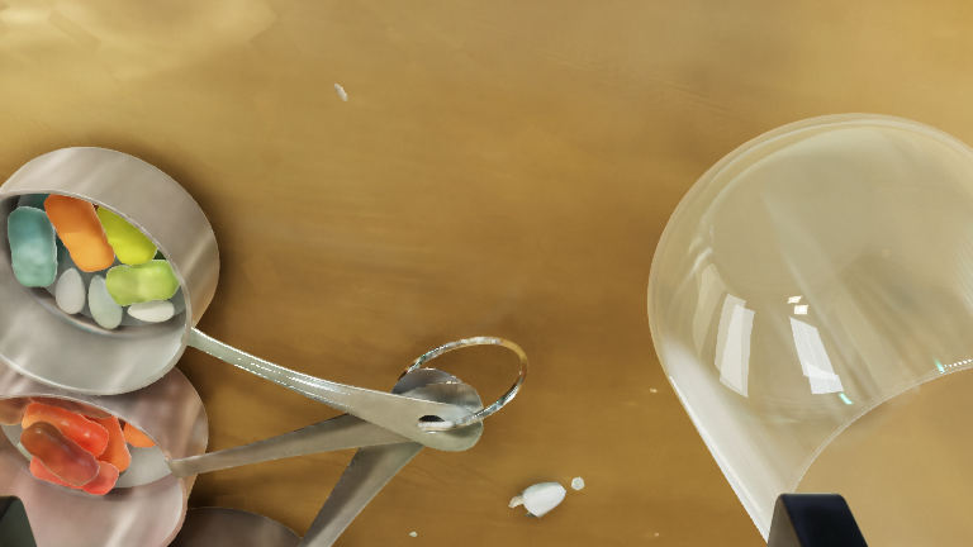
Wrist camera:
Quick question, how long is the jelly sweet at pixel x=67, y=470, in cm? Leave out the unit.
2.4
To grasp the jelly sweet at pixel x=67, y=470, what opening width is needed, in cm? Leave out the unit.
1.1
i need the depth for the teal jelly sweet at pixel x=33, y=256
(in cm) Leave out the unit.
24.4
